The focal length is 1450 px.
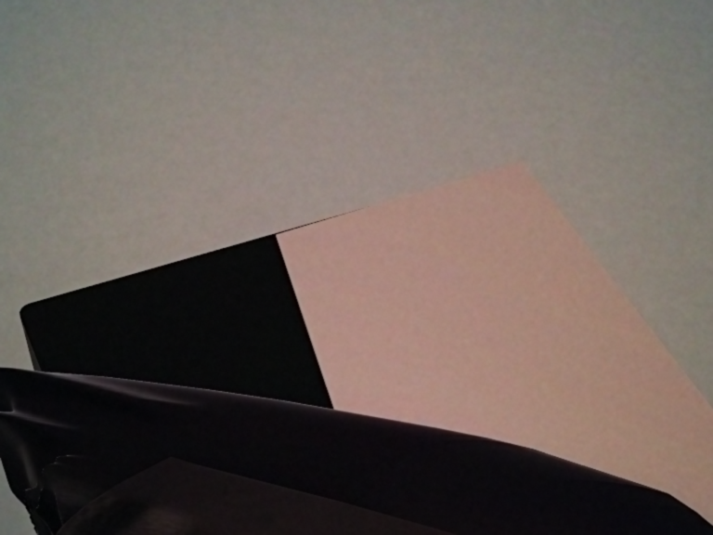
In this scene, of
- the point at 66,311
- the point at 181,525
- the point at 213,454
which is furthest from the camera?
the point at 66,311

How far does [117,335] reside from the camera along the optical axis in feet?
3.411

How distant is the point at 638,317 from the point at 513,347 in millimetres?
96

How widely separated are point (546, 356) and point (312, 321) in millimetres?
169

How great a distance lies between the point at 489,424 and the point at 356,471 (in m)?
0.111

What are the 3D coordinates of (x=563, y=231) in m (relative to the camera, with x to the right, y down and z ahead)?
(0.159, -0.027, 1.104)

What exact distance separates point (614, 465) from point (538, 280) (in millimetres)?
175

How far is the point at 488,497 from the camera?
0.893 meters

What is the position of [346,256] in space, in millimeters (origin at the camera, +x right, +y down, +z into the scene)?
(-7, -8, 1089)

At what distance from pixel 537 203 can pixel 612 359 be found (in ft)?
0.551

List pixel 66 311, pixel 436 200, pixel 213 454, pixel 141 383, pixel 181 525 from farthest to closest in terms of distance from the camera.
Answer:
pixel 436 200, pixel 66 311, pixel 141 383, pixel 213 454, pixel 181 525

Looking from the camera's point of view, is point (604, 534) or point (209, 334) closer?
point (604, 534)

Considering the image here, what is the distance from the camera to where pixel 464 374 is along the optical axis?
1.002 metres

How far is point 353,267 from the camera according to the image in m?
1.080

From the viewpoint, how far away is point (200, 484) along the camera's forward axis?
0.885 m

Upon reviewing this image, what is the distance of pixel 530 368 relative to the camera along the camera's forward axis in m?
1.006

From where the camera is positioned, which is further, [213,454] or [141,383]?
[141,383]

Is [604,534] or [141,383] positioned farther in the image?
[141,383]

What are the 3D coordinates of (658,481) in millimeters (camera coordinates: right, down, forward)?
(195, 138, 934)

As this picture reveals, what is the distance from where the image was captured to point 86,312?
3.467 feet

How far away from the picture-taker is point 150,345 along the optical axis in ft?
3.386

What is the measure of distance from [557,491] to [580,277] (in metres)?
0.219

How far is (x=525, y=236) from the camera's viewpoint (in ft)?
3.614
